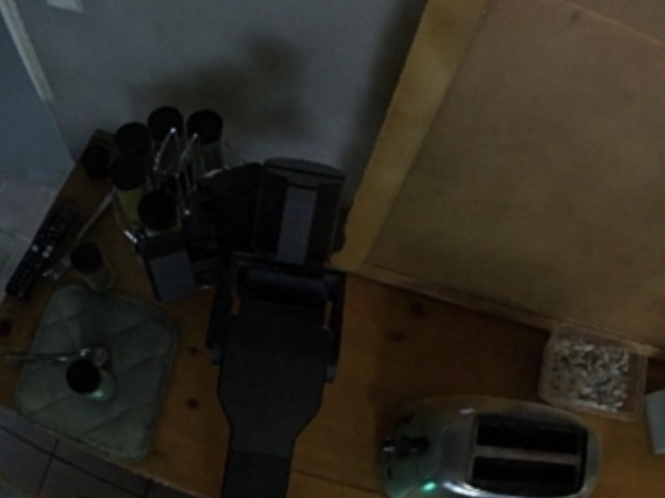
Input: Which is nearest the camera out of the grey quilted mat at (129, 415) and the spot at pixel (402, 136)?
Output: the spot at pixel (402, 136)
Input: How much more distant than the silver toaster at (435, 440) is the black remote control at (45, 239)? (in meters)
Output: ~0.168 m
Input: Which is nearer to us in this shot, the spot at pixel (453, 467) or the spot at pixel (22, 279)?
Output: the spot at pixel (453, 467)
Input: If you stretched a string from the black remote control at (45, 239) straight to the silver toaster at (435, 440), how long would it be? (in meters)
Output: ~0.617 m
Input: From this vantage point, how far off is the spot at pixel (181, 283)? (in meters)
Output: ~0.433 m
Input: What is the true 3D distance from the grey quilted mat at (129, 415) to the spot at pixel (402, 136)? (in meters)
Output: ~0.506 m
